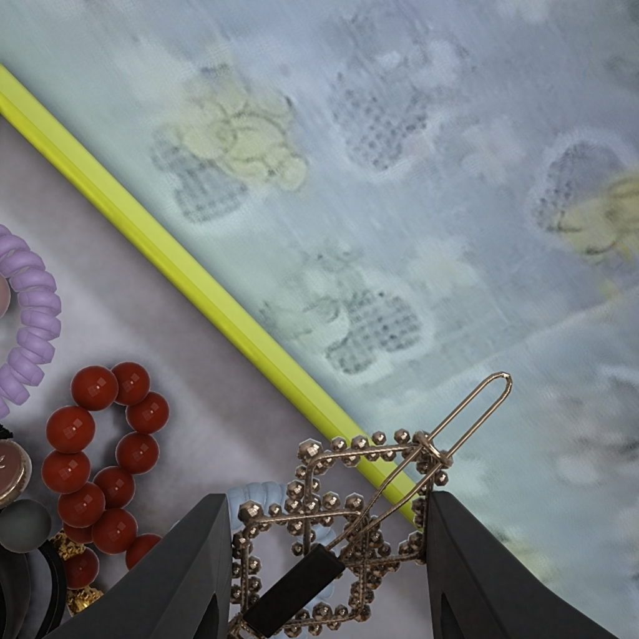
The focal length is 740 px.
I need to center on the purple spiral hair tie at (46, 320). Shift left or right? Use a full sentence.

To line up with the purple spiral hair tie at (46, 320), the gripper must shift left.

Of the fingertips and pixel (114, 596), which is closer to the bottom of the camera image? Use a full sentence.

Pixel (114, 596) is closer to the bottom edge than the fingertips.

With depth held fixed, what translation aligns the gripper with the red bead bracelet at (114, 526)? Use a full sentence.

The planar move that aligns the end effector with the red bead bracelet at (114, 526) is 4.9 centimetres to the left and 3.9 centimetres down.

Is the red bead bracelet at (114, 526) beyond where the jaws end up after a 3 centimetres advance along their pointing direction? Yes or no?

yes

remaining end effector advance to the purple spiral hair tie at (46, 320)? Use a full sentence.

The forward distance from the fingertips along the gripper's pointing direction to the purple spiral hair tie at (46, 320) is 6.2 centimetres.

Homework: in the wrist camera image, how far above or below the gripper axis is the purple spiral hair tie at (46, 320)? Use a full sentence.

In gripper coordinates, the vertical delta from the gripper's pointing axis to the purple spiral hair tie at (46, 320) is 0.4 centimetres up.

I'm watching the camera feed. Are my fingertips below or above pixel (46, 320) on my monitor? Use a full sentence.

The fingertips appear below pixel (46, 320) in the image.

